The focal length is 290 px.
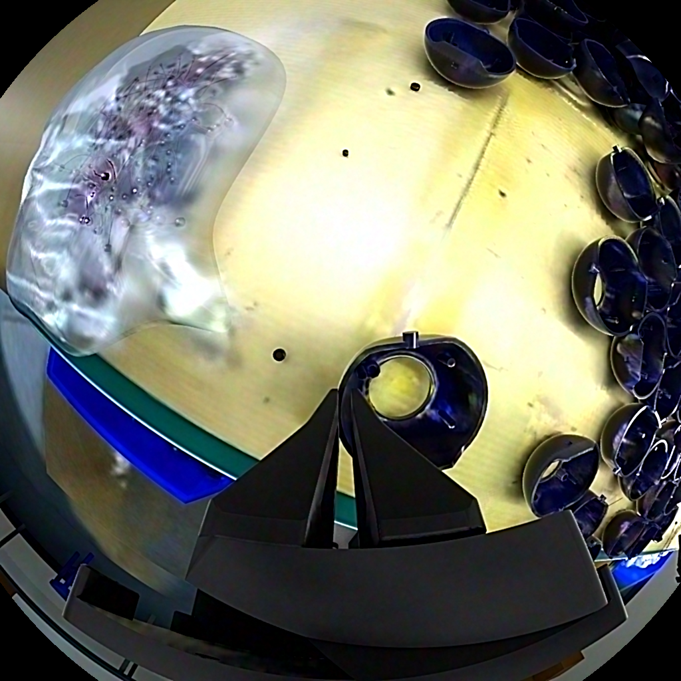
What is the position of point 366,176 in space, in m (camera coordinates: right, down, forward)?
(0.015, -0.098, 0.152)

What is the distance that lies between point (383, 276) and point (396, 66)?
0.164m

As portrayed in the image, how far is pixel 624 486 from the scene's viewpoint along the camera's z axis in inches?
5.89

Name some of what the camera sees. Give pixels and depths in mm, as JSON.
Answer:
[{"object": "dark blue shell", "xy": [624, 274], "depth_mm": 133}, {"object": "translucent plastic bag", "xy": [187, 138], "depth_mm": 126}]

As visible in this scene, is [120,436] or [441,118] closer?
[441,118]

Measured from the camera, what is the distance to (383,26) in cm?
13.1

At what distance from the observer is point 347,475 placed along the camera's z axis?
0.176 meters

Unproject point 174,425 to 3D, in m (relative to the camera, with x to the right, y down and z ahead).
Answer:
(-0.121, 0.062, 0.179)

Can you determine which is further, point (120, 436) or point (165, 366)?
point (120, 436)

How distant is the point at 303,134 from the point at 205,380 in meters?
0.170

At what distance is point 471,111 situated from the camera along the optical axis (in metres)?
0.141

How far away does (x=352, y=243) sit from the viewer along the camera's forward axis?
0.517ft

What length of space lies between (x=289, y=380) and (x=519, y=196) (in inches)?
7.56

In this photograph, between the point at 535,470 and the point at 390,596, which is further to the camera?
the point at 535,470

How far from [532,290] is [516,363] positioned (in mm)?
49

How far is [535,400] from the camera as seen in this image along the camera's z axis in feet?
0.543

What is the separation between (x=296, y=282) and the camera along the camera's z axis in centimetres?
16.1

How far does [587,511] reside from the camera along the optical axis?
0.164m
